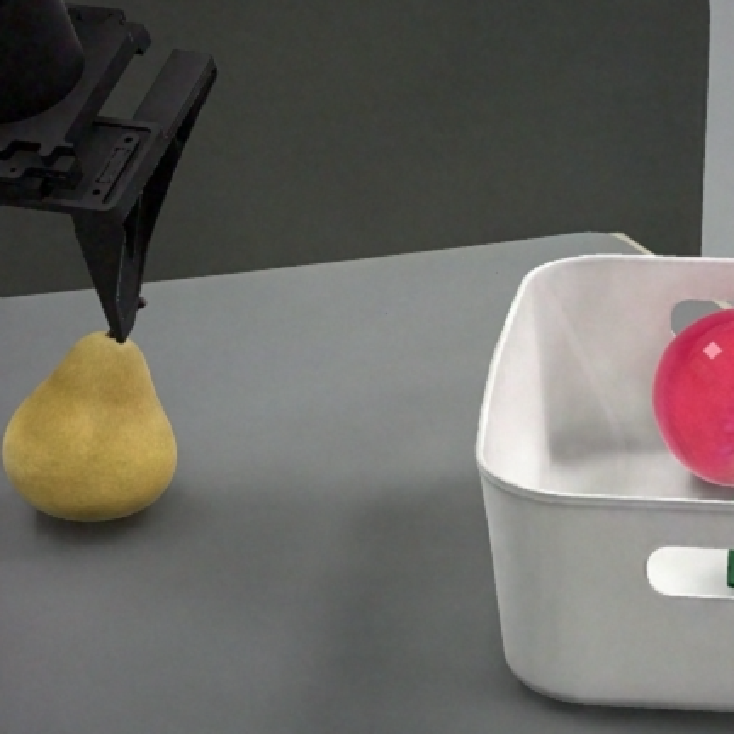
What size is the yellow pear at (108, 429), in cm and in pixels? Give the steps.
Physical size ≈ 7.4 cm
Edge pixels: (37, 509), (151, 382)
Apparent size = √((151 - 37)² + (509 - 382)²) = 171 px
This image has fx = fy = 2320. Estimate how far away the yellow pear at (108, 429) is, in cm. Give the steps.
Depth = focal length × physical size / apparent size = 2320 × 7.4 / 171 = 100.4 cm
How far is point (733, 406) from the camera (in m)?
1.023
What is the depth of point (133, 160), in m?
0.925
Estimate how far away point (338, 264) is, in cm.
137.3
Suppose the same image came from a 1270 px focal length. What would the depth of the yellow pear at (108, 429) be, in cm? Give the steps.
Depth = focal length × physical size / apparent size = 1270 × 7.4 / 171 = 55.0 cm
